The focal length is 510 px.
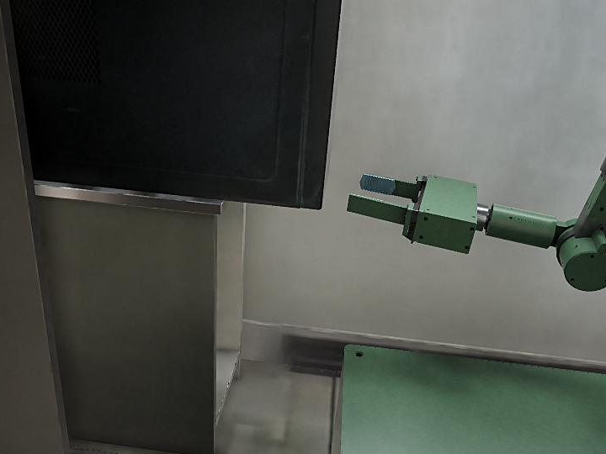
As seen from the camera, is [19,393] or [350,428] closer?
[350,428]

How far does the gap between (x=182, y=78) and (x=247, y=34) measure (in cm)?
9.0

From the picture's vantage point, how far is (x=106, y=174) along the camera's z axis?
0.628m

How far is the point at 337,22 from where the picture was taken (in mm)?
533

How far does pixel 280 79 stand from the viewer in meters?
0.563

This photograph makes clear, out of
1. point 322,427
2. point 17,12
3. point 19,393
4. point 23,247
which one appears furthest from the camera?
point 322,427

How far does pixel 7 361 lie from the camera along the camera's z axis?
68.9 centimetres

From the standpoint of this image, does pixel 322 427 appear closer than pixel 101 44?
No

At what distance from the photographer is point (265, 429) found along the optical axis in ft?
2.901

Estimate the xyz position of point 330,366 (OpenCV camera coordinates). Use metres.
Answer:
(0.056, 0.286, 1.035)

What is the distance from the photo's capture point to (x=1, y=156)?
57.5 centimetres

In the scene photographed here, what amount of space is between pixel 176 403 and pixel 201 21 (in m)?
0.553

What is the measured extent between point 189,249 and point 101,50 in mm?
260

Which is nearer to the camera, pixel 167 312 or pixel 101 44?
pixel 101 44

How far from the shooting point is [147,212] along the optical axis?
65.7 cm

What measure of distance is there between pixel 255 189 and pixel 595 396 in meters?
0.516

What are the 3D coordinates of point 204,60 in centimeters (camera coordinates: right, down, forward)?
(-10.8, -18.4, 56.3)

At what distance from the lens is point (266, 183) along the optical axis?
0.611 m

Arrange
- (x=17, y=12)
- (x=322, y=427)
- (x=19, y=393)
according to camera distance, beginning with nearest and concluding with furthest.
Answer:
1. (x=17, y=12)
2. (x=19, y=393)
3. (x=322, y=427)

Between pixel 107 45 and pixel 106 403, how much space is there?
536 mm

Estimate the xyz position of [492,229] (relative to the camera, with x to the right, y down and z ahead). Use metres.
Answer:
(0.247, 0.003, 0.661)

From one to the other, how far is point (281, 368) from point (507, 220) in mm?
572

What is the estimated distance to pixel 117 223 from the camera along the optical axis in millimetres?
668
